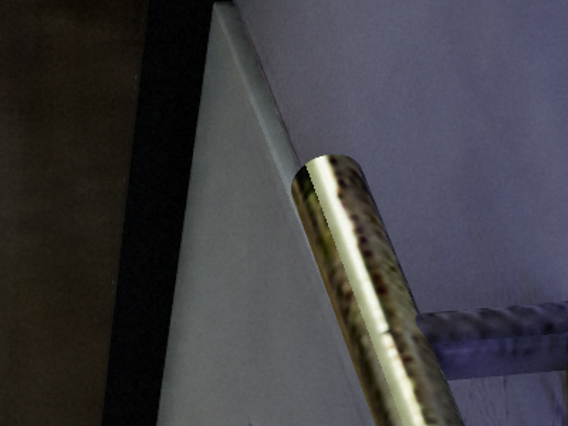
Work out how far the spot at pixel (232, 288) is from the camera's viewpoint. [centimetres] 53.8
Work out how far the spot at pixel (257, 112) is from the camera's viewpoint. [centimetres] 50.9
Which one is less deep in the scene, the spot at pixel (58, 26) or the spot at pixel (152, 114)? spot at pixel (152, 114)
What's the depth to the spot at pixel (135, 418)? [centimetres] 63.5
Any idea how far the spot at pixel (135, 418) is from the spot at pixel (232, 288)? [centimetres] 10.7
